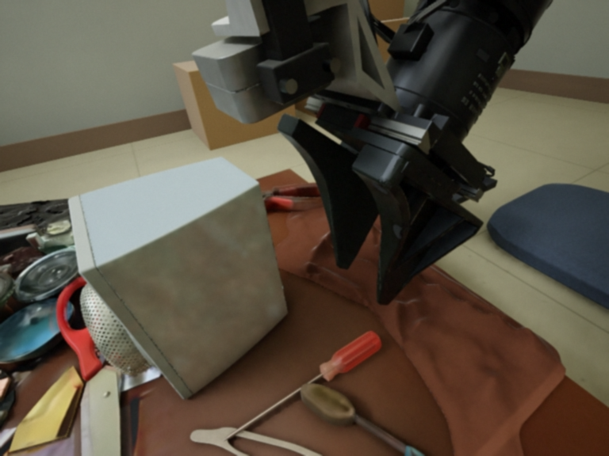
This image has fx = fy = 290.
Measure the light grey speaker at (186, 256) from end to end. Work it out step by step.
Real span ≈ 17.6 cm
Edges: (163, 171), (218, 375)
Apparent span = √((218 - 163)² + (375 - 171)²) = 211 px
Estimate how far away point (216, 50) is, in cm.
10.7
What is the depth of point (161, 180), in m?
0.226
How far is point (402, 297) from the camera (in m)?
0.306
